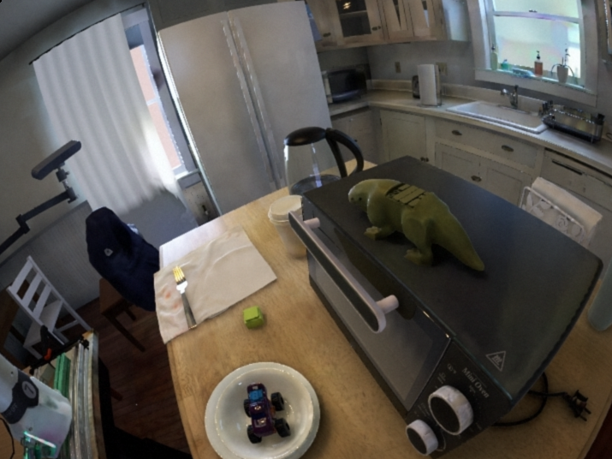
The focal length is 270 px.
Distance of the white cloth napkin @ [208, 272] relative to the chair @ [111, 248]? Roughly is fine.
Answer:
72 cm
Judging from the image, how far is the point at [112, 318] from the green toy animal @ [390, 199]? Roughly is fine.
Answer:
177 cm
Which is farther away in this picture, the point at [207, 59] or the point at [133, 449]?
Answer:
the point at [207, 59]
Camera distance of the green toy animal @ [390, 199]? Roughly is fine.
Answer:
23 cm
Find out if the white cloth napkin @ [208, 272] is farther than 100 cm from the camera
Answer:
no
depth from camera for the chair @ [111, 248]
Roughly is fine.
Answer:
97 cm
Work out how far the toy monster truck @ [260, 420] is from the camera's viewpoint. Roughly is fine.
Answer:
26 cm
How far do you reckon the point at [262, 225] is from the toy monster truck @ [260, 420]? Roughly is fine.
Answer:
53 cm
